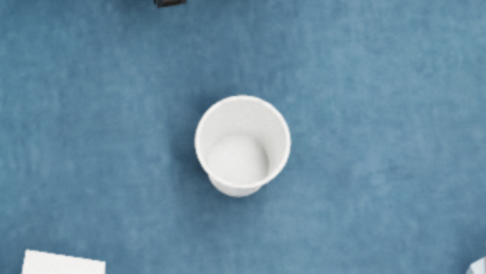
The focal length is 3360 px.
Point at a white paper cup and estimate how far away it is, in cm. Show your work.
Location: (232, 155)
Edge pixels: (214, 104), (269, 180)
Apparent size = √((269 − 214)² + (180 − 104)²) = 94 px
Actual size ≈ 7.5 cm
Distance from the camera = focal length × actual size ÷ apparent size = 3360 × 7.5 ÷ 94 = 268.1 cm
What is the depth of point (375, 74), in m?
2.77
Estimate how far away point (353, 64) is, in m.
2.78
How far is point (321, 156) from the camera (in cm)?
275.3
